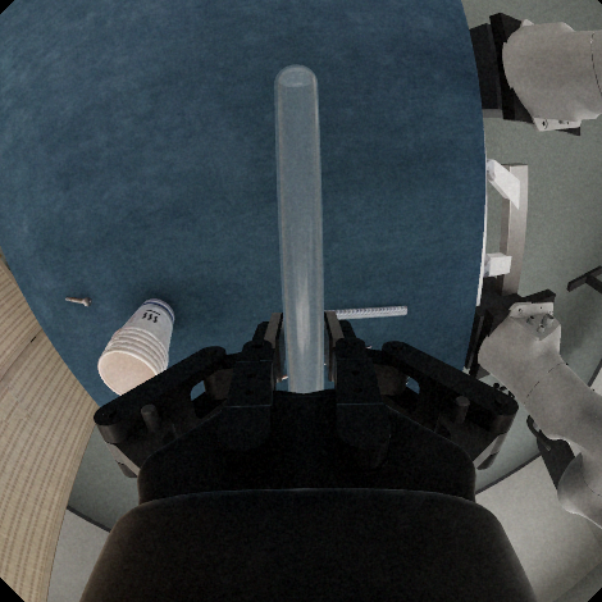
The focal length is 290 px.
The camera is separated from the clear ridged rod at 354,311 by 39 cm.
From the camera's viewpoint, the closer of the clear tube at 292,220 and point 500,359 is the clear tube at 292,220.
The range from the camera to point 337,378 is 8 cm.
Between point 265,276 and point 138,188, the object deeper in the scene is point 265,276.
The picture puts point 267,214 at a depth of 32 cm.
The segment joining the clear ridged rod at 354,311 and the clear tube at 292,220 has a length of 29 cm.
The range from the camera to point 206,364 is 10 cm.
